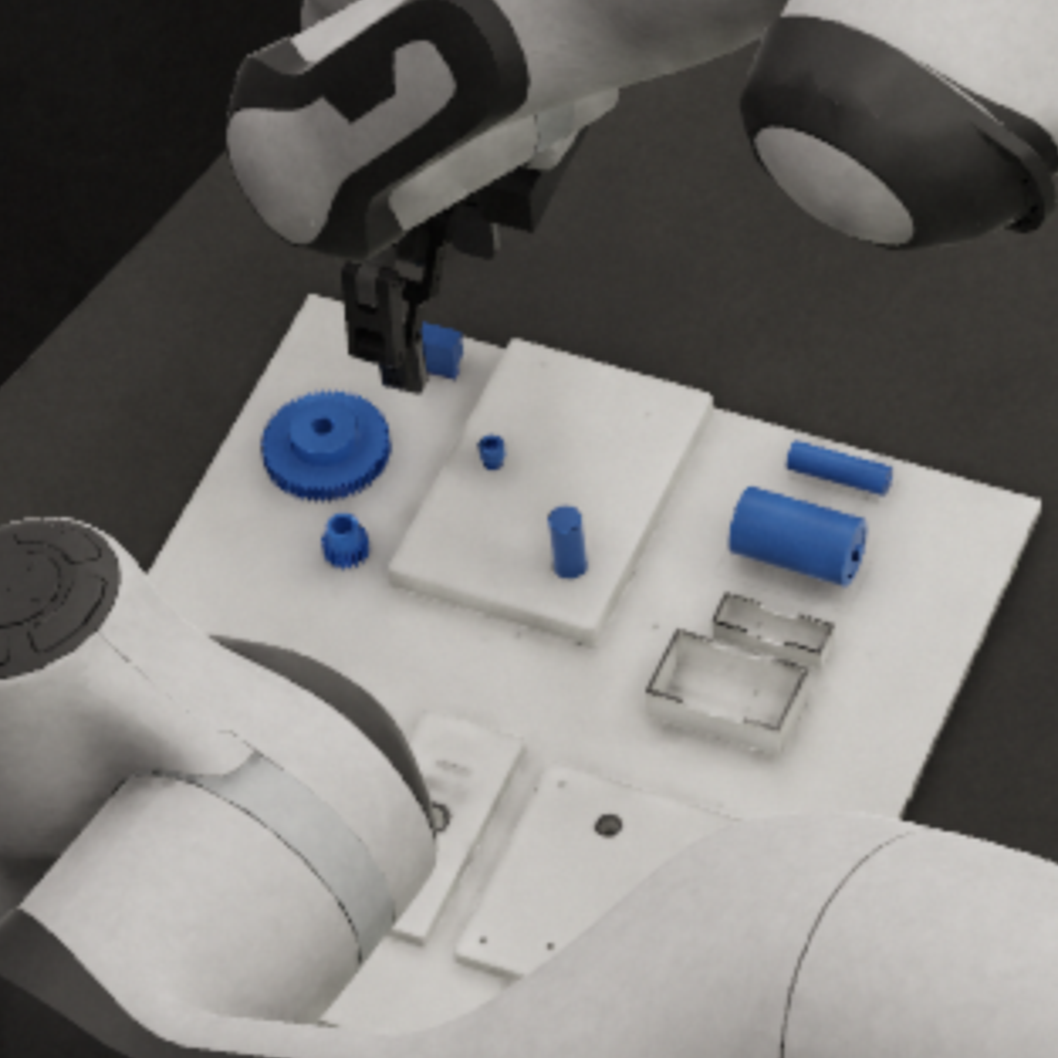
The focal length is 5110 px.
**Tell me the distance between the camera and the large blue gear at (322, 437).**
2.45 m.

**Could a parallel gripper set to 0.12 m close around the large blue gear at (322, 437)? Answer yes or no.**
Yes.

